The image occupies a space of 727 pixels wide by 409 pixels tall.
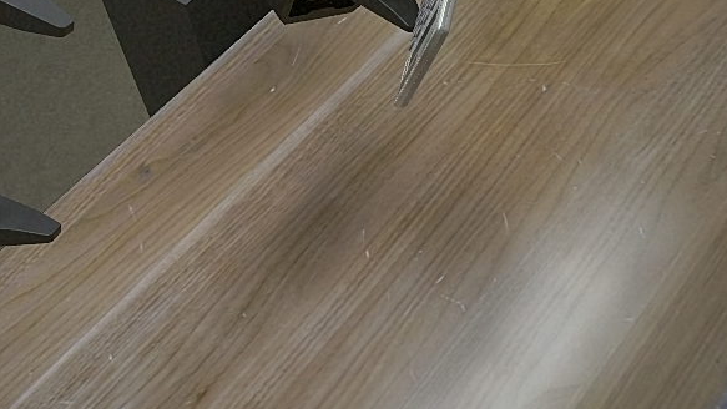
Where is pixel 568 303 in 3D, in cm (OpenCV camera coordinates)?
(13.0, 6.3, 62.8)

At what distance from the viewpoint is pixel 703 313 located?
0.615 meters

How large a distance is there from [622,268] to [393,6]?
24.0 centimetres

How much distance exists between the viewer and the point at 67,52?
83.05 inches

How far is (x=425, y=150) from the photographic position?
715 millimetres

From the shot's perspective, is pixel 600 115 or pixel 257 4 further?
pixel 257 4

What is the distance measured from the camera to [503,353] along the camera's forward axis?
2.003 ft

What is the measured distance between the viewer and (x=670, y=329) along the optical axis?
2.002 ft

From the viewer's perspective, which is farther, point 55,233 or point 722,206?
point 722,206

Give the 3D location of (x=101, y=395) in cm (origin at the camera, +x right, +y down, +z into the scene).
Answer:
(-17.0, 12.5, 61.8)

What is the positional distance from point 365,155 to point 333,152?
0.081 ft

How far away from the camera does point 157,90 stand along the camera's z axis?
3.343 ft

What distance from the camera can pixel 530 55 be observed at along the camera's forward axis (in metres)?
0.761

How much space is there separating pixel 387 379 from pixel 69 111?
156.1cm

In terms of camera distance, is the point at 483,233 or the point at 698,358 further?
the point at 483,233

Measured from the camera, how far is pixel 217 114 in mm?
758

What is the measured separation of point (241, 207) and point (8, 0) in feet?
1.222
